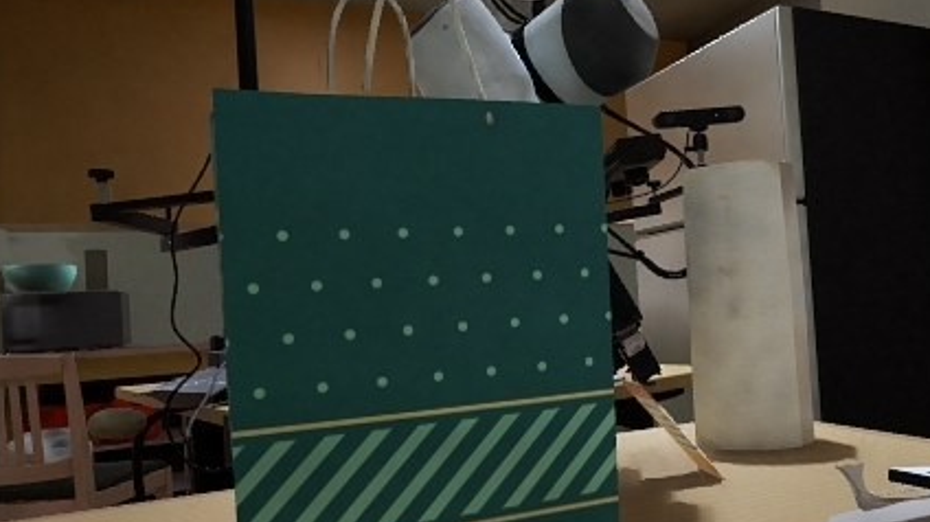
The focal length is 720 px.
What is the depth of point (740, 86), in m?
2.04
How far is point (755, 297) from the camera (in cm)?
70.6
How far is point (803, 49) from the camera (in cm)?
192.8
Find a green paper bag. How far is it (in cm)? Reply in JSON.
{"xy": [420, 430], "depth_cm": 38.6}
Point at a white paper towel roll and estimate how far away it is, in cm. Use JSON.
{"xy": [740, 347], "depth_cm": 70.8}
